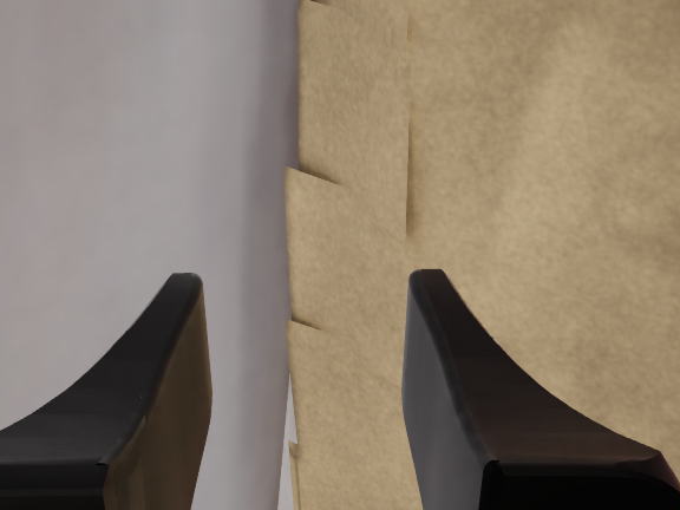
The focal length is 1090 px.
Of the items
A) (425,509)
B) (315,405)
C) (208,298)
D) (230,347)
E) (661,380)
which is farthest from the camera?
(230,347)

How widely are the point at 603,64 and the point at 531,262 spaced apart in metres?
0.082

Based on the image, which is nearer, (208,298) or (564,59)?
(564,59)

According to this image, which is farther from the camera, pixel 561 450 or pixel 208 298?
pixel 208 298

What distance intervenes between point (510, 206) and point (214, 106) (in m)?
0.164

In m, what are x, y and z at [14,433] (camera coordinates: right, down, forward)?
(-0.037, 0.021, 0.125)

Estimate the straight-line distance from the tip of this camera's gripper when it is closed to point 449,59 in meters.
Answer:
0.226

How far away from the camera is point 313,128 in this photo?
464 millimetres

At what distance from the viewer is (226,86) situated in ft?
1.649

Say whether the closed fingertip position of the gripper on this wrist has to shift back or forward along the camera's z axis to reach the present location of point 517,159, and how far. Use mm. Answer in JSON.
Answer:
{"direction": "forward", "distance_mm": 207}

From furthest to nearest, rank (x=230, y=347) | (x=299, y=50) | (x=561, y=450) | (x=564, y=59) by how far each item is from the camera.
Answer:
1. (x=230, y=347)
2. (x=299, y=50)
3. (x=564, y=59)
4. (x=561, y=450)

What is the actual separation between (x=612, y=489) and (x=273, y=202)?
1.551 ft

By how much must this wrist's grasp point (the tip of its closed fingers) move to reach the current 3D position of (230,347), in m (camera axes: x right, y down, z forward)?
(-0.054, 0.039, 0.415)

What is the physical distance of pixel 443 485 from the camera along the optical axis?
14.5cm

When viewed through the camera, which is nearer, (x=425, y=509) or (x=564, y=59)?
(x=425, y=509)

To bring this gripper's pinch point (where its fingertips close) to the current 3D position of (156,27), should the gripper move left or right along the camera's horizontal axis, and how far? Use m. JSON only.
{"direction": "left", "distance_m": 0.070}

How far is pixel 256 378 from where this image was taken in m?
0.639

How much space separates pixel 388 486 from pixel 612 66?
0.230 meters

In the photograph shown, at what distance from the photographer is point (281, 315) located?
2.083 feet

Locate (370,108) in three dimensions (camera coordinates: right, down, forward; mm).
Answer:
(12, -57, 425)

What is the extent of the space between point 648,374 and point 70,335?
24.3 cm

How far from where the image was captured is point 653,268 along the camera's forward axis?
1.244ft

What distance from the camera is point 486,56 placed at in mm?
381

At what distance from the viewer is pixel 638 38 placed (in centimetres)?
34.8

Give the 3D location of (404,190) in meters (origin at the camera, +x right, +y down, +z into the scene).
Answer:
(0.025, -0.025, 0.420)

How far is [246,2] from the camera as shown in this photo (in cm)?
49.1

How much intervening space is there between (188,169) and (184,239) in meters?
0.037
